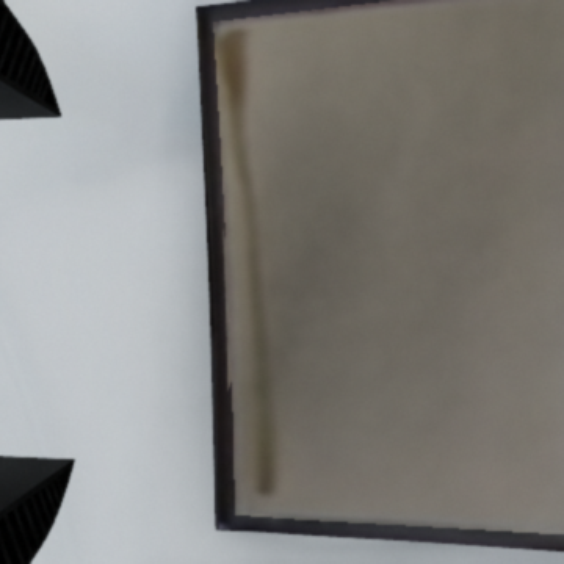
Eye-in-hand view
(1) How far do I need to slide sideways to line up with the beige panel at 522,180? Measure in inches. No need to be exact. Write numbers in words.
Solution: six inches right
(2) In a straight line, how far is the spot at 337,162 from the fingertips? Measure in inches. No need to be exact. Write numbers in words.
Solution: four inches
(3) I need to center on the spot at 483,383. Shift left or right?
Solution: right
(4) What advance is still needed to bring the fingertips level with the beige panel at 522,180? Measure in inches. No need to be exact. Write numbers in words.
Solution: one inch
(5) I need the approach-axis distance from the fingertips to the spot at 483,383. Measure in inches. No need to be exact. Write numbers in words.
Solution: one inch
